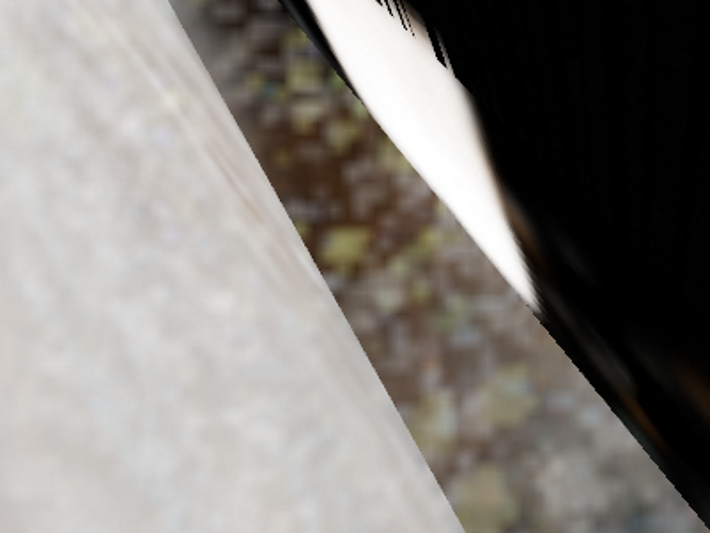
> Is the spot at pixel 673,151 farther from the camera than the spot at pixel 556,360? Write 1 for yes and 0 for no.
0
> Is the spot at pixel 177,131 farther from the camera than the spot at pixel 551,20? Write 1 for yes and 0 for no.
1
> Is the spot at pixel 650,197 farther from the camera than the spot at pixel 592,392? Write 1 for yes and 0 for no.
0
> Quick one: depth of the spot at pixel 574,75, in millimeters? Reply in plain English.
Roughly 534 millimetres from the viewpoint.
> How far do you reckon the spot at pixel 650,197 is from the spot at pixel 673,151, in millimeters? Reply in plain English.
They're about 90 millimetres apart.
> How distant is the spot at pixel 556,360 from the spot at pixel 551,20, in millimeters? Reply in plain English.
That's roughly 1088 millimetres.
